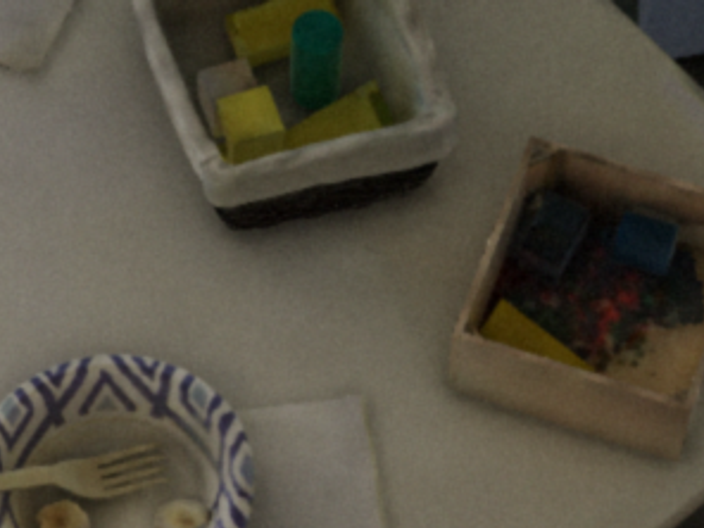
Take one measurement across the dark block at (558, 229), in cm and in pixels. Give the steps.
True size ≈ 4.5 cm
Opposite edges: (535, 276), (572, 202)
Apparent size = √((572 − 535)² + (276 − 202)²) = 83 px
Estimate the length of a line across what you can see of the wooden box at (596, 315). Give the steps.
True size ≈ 14.5 cm
Opposite edges: (561, 425), (644, 169)
Apparent size = √((644 − 561)² + (425 − 169)²) = 269 px
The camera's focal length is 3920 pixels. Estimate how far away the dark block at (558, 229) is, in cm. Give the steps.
Distance = focal length × true size ÷ apparent size = 3920 × 4.5 ÷ 83 = 212.5 cm
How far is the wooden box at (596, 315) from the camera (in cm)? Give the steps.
Distance = focal length × true size ÷ apparent size = 3920 × 14.5 ÷ 269 = 211.3 cm
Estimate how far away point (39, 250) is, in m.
2.17
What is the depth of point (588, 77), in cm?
220.9
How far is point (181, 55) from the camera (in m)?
2.21
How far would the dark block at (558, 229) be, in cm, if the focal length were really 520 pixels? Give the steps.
Distance = focal length × true size ÷ apparent size = 520 × 4.5 ÷ 83 = 28.2 cm
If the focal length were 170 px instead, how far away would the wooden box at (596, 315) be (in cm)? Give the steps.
Distance = focal length × true size ÷ apparent size = 170 × 14.5 ÷ 269 = 9.2 cm
